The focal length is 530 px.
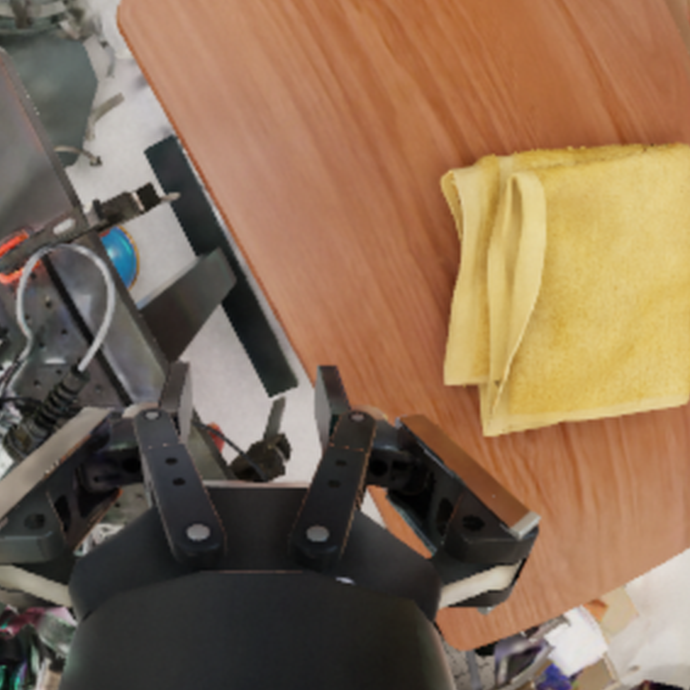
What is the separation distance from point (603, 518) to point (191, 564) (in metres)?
0.390

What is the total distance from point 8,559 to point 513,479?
34.3 cm

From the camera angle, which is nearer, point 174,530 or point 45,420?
point 174,530

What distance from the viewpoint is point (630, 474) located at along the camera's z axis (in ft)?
1.233

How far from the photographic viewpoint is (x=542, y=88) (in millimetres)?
286

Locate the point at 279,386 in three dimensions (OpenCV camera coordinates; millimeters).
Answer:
(-138, 88, 1114)

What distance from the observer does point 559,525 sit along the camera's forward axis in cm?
38.9

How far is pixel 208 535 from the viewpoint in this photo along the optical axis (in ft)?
0.343

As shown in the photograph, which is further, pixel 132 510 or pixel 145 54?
pixel 132 510

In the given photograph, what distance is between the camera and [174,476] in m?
0.121

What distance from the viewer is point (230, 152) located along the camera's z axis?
0.296 metres

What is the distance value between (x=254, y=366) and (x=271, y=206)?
0.814 meters

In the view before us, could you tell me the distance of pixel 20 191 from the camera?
0.336 metres

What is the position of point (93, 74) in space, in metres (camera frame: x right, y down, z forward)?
(-0.489, -0.547, 0.881)

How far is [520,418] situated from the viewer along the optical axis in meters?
0.335

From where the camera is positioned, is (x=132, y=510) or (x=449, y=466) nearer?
(x=449, y=466)

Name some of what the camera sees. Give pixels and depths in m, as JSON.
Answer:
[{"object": "yellow towel", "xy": [564, 249], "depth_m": 0.302}]

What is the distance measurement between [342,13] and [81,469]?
27.8 cm
